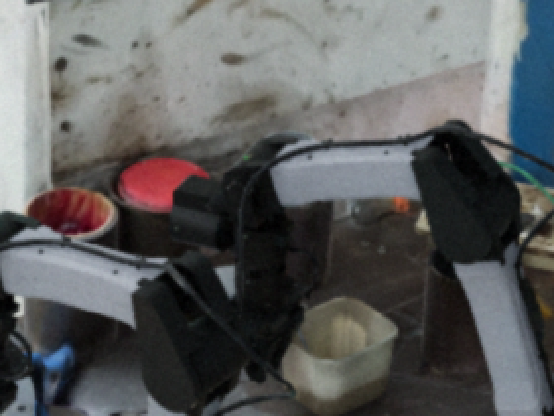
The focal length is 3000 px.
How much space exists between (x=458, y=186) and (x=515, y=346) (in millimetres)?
195

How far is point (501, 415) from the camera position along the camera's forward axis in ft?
10.385

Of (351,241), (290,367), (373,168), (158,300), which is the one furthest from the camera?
(351,241)

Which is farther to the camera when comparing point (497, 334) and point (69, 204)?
point (69, 204)

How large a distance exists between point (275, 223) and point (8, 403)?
357 mm

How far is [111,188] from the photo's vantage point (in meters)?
3.497

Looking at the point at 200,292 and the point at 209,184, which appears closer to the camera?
the point at 200,292

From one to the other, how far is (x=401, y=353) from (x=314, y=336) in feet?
0.391

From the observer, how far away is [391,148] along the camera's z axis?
10.143 ft

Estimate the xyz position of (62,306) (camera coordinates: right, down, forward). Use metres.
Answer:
(-0.247, 0.113, 3.456)

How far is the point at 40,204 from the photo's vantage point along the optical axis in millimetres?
3480

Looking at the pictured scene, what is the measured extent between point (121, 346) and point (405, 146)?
0.584 m

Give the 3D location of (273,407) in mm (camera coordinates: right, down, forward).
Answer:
(-4, 227, 3429)

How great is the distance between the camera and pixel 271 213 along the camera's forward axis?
3.206 meters

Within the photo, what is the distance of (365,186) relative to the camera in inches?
122.54

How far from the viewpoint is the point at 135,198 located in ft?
11.351

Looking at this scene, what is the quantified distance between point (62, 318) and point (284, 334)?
0.304 m

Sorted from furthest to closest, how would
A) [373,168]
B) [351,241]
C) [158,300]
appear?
[351,241] > [373,168] > [158,300]

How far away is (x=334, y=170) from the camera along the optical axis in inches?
122.90

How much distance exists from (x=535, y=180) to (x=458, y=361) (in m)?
0.313

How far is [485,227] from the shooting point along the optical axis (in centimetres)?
304.5

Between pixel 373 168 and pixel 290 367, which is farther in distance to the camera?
pixel 290 367

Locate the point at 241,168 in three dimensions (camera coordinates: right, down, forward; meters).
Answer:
(-0.037, -0.042, 3.162)
